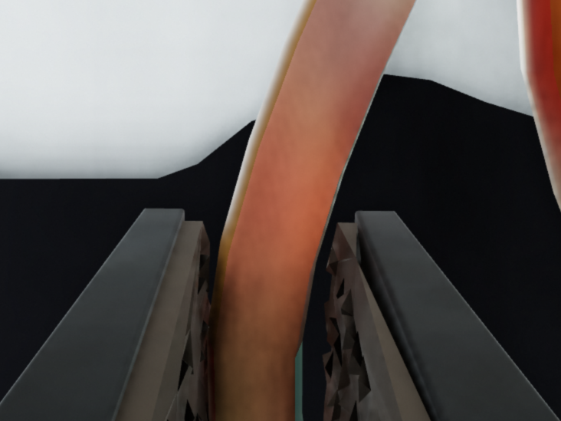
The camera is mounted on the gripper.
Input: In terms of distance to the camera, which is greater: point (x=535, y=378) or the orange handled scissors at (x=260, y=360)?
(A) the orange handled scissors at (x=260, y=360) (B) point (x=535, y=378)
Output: B
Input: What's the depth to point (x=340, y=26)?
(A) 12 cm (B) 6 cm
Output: B
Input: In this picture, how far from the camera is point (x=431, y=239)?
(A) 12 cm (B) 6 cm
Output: A
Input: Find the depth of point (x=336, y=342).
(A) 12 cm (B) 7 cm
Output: B
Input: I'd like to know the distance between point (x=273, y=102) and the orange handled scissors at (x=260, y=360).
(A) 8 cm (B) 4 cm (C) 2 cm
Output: C
